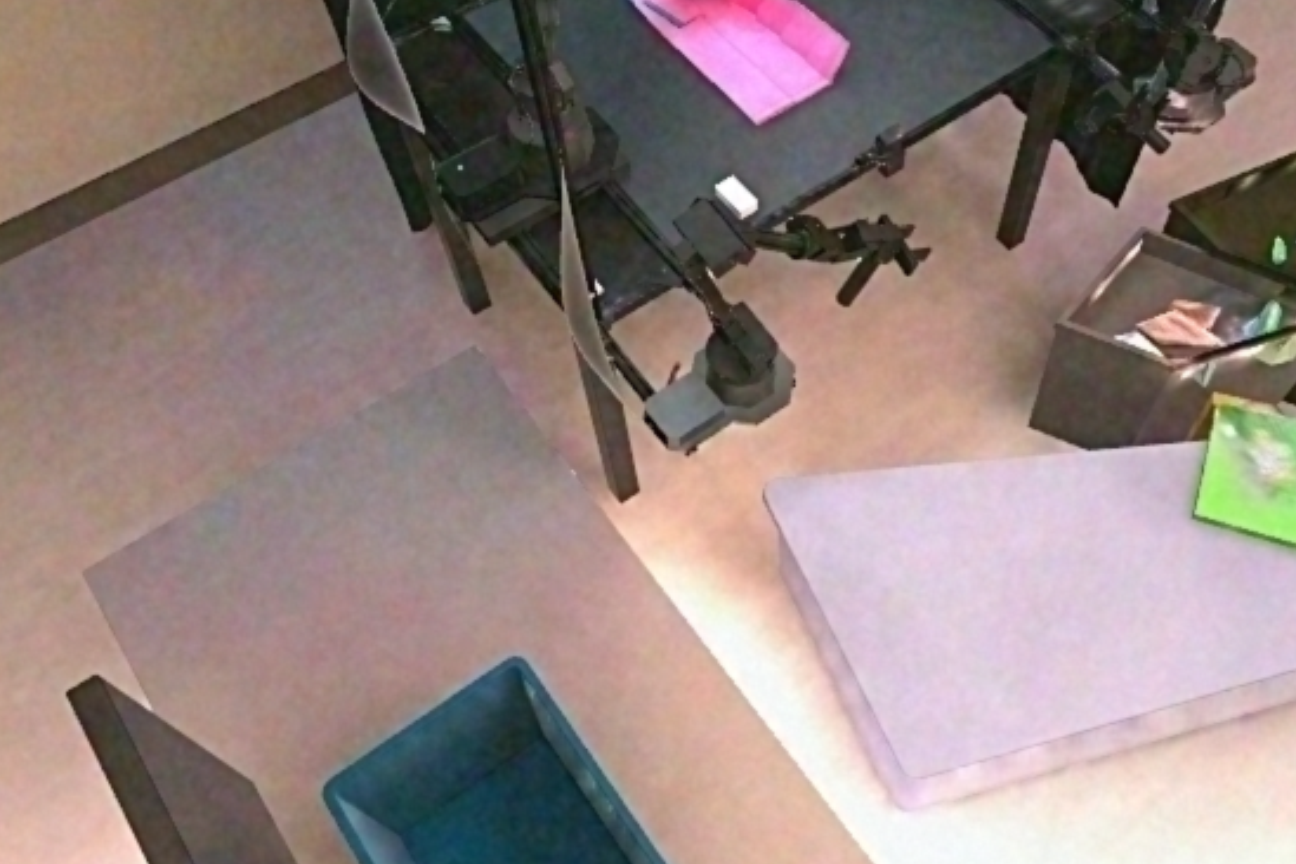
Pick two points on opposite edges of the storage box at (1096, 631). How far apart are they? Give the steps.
Physical size ~ 56.0 cm
Edge pixels: (1045, 455), (1130, 747)
Size in pixels = sqrt((1130 - 1045)**2 + (747 - 455)**2) = 304 px
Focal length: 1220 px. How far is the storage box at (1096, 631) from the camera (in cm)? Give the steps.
Depth = focal length * physical size / size in pixels = 1220 * 56.0 / 304 = 224.7 cm
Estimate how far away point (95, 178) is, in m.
2.91
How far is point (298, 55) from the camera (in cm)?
301.9
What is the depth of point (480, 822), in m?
1.56
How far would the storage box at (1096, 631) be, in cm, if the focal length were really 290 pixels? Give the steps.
Depth = focal length * physical size / size in pixels = 290 * 56.0 / 304 = 53.4 cm
